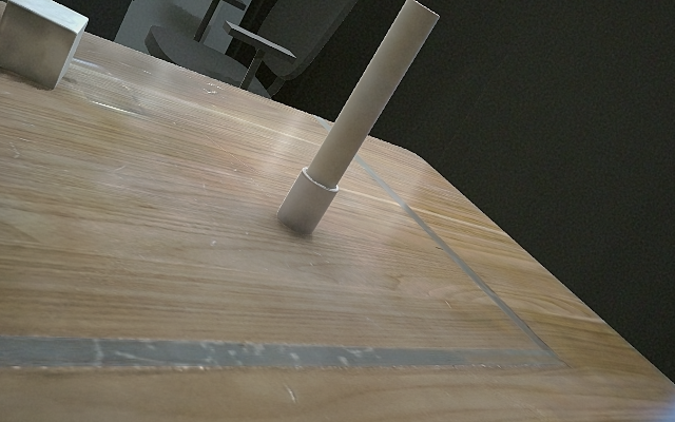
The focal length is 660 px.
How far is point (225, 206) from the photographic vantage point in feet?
1.62

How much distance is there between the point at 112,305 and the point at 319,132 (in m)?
0.53

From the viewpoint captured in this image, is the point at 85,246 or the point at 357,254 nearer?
the point at 85,246

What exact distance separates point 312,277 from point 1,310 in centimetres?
22.5

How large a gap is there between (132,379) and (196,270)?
0.369 feet

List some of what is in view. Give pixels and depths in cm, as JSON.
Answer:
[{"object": "white pipe", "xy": [404, 43], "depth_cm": 47.3}]

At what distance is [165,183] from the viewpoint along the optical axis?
1.557 feet

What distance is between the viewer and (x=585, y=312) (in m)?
0.77

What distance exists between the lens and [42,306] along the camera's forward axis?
0.983 feet

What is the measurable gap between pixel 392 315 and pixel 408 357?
4.8cm

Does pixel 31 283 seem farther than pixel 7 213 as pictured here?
No

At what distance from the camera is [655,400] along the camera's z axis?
0.64 metres

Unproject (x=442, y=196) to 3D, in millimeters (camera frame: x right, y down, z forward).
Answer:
(141, -19, 887)

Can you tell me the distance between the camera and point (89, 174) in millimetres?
426

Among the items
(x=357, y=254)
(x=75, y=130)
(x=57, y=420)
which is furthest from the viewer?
(x=357, y=254)

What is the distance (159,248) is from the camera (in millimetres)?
395

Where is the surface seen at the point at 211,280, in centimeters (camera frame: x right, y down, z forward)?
(-7.5, 4.1, 39.6)

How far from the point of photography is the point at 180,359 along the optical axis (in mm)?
319
